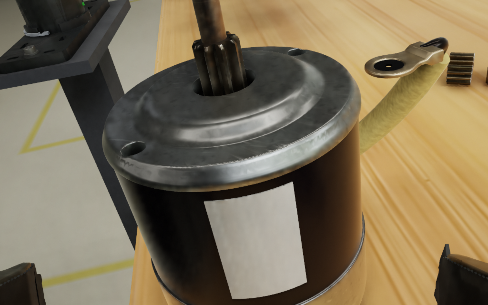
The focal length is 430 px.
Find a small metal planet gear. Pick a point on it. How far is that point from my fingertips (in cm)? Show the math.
Where the fingertips would meet: pixel (240, 281), depth ≈ 10.0 cm
Small metal planet gear: pixel (459, 76), depth ≈ 25.2 cm
Forward = object depth − fingertip depth = 25.2 − 10.0 = 15.2 cm
Right of the fingertips ≈ 12.5 cm
Down from the fingertips ≈ -7.4 cm
Total distance = √(forward² + right² + down²) = √(15.2² + 12.5² + (-7.4)²) = 21.0 cm
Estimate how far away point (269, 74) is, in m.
0.11
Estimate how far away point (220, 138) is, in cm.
9.5
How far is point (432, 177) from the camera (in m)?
0.20
